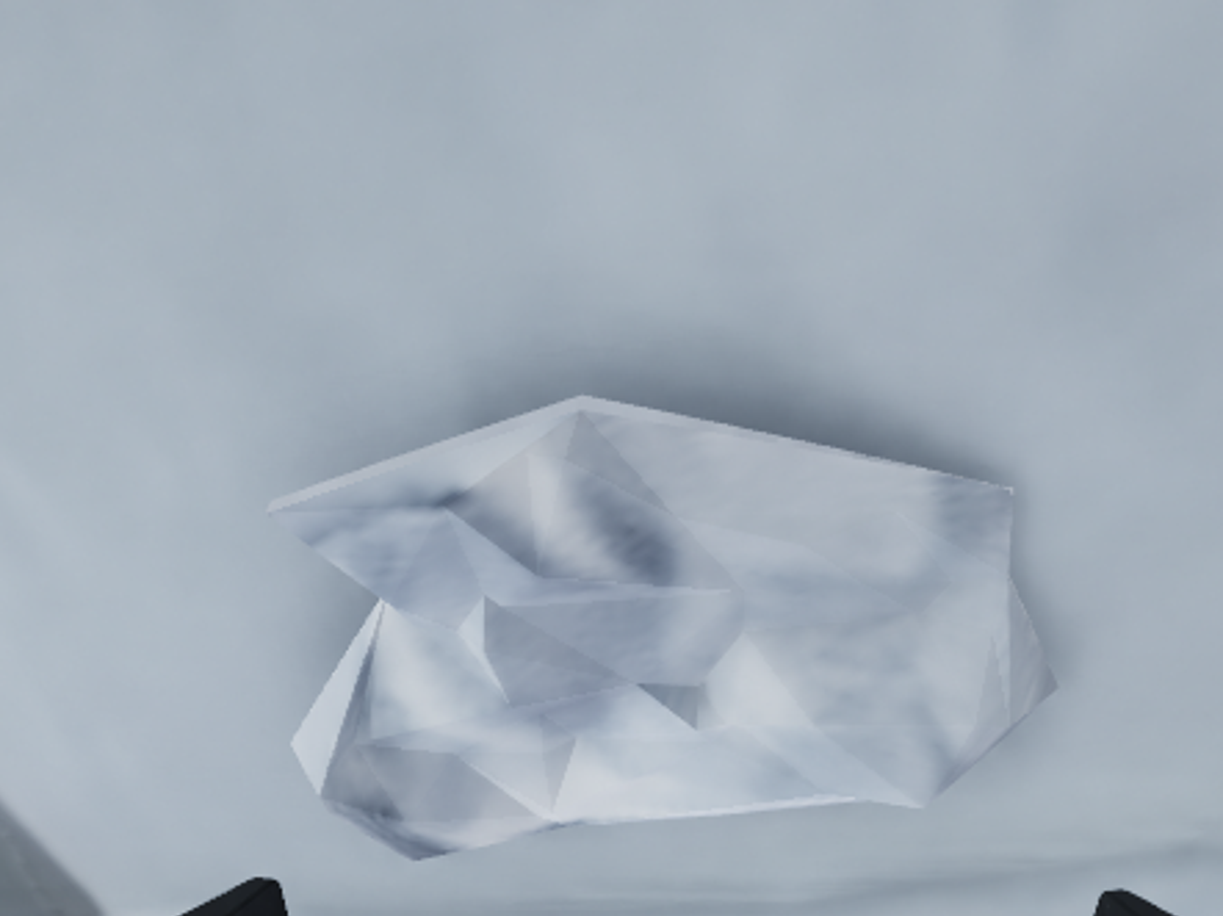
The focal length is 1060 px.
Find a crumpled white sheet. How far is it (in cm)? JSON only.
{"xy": [635, 593], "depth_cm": 11.9}
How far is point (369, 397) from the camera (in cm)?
11.7
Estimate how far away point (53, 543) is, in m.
0.134
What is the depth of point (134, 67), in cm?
8.8
